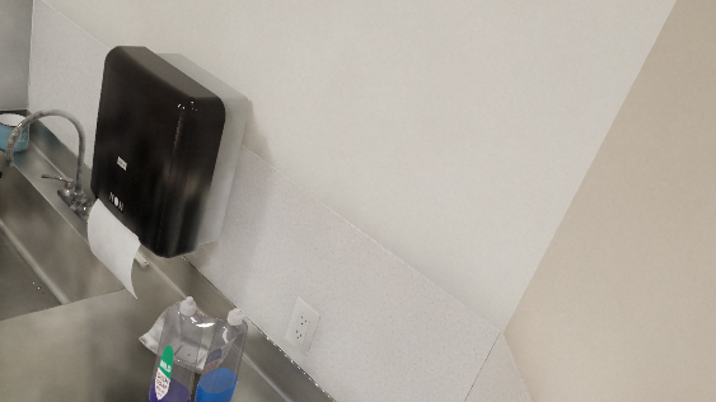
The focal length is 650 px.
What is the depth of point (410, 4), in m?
1.065
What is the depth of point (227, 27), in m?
1.387
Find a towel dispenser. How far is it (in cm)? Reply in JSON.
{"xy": [153, 138], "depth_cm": 130.0}
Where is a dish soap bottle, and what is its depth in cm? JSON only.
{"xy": [173, 369], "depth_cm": 125.8}
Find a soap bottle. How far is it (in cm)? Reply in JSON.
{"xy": [225, 369], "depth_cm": 130.3}
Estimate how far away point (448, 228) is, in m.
1.093
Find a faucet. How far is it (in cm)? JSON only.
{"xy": [65, 194], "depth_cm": 188.7}
